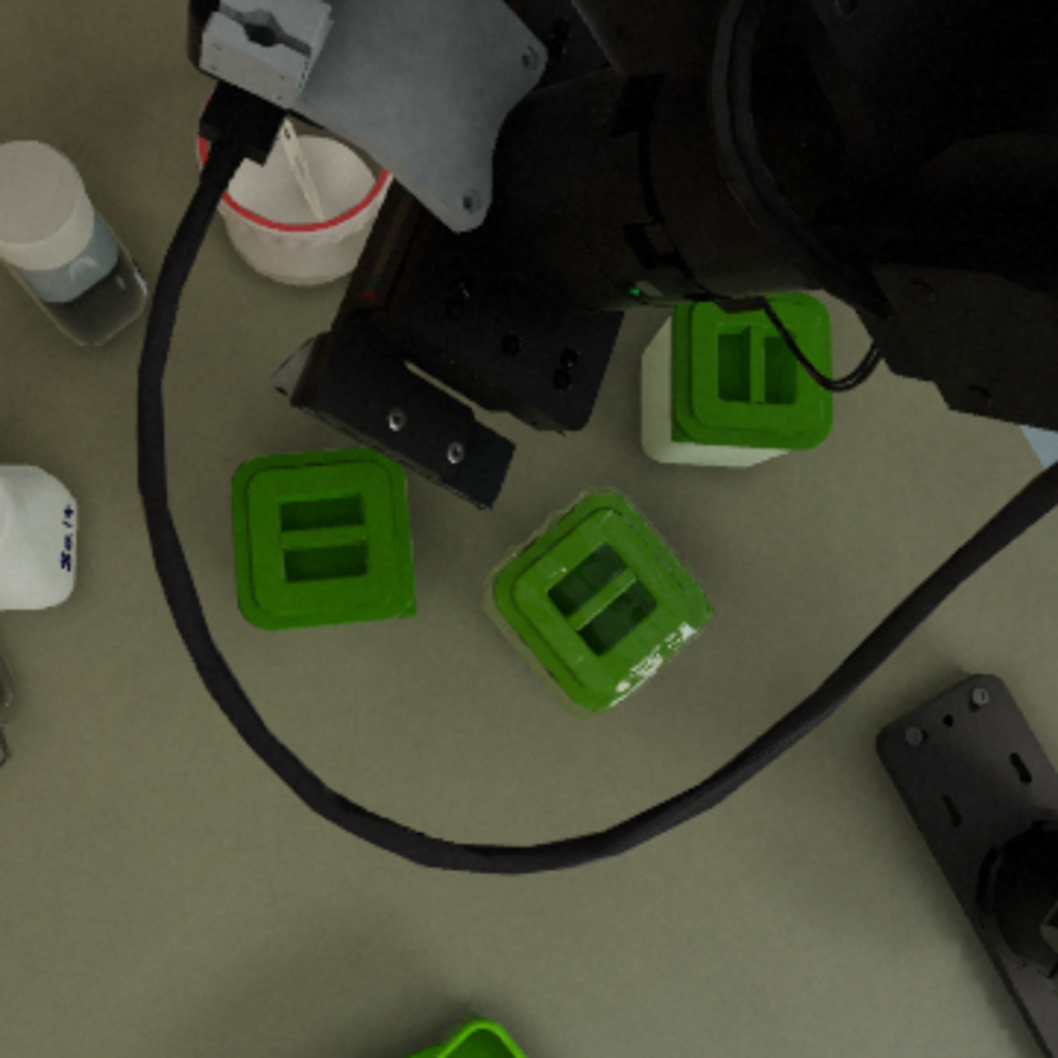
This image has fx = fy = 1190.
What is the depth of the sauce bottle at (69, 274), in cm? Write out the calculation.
True span ≈ 4.3 cm
Opposite edges: (36, 301), (117, 237)
Span in the image = sqrt((117 - 36)^2 + (301 - 237)^2) = 103 px
Distance = focal length * true span / span in the image = 1190 * 4.3 / 103 = 49.7 cm
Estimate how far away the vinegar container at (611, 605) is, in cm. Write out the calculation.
True span ≈ 7.6 cm
Opposite edges: (536, 529), (656, 674)
Span in the image = sqrt((656 - 536)^2 + (674 - 529)^2) = 188 px
Distance = focal length * true span / span in the image = 1190 * 7.6 / 188 = 48.1 cm
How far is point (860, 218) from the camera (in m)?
0.184
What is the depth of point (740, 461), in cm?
57.0
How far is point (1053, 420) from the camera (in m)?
0.173
